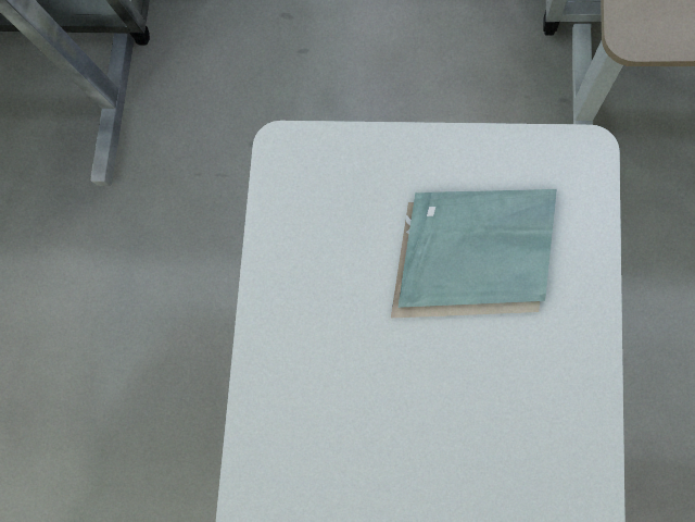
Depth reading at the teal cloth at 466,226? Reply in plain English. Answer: The distance between the camera and the teal cloth at 466,226 comes out to 1.09 m.
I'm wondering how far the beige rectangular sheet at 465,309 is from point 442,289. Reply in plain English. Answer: Measured point to point, point 442,289 and the beige rectangular sheet at 465,309 are 0.05 m apart.
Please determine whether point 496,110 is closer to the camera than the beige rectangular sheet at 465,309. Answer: no
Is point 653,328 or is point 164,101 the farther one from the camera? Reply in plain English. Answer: Seen from the camera, of point 653,328 and point 164,101 the further one is point 164,101.
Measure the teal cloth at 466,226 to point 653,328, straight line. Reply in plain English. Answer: Measured point to point, the teal cloth at 466,226 and point 653,328 are 1.05 m apart.
